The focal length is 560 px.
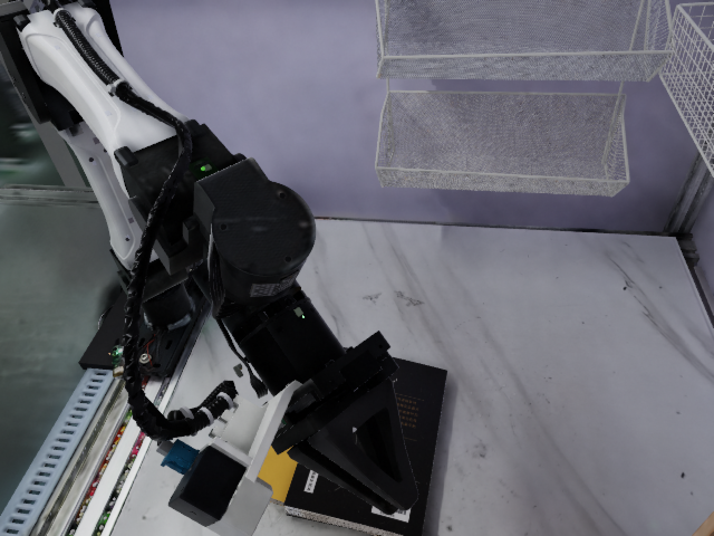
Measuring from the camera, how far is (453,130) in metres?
0.878

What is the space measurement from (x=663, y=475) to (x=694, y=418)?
0.302 feet

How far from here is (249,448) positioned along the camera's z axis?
0.331 meters

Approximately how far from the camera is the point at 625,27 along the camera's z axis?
0.733 meters

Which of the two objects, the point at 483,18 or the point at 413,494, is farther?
the point at 483,18

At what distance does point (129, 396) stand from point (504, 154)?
0.723 metres

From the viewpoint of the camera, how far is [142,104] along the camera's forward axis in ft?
1.307

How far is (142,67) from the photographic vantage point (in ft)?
2.921

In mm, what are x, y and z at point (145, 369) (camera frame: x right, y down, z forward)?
(-278, 133, 737)

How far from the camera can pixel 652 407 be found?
2.210 feet

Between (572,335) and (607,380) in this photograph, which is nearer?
(607,380)

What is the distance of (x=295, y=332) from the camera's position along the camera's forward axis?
1.171ft

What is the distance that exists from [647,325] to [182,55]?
0.784 m

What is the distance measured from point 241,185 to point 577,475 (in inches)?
20.28

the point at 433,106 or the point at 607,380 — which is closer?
the point at 607,380

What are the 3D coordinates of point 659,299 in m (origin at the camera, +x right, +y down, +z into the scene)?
(0.428, 0.045, 0.793)

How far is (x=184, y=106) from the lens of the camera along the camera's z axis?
0.929 meters
